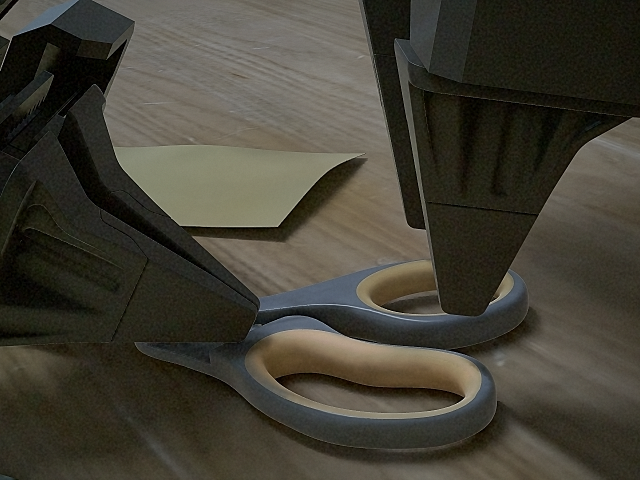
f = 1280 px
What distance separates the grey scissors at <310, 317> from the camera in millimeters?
375
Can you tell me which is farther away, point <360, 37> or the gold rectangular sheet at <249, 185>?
point <360, 37>
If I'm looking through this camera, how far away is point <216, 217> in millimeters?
465
